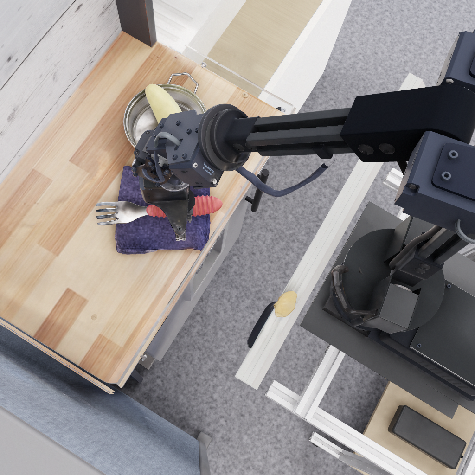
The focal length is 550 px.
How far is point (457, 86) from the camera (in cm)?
27.9
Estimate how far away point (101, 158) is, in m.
0.676
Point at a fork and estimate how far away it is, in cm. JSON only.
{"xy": [129, 208], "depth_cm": 62.5}
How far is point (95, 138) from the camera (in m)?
0.683
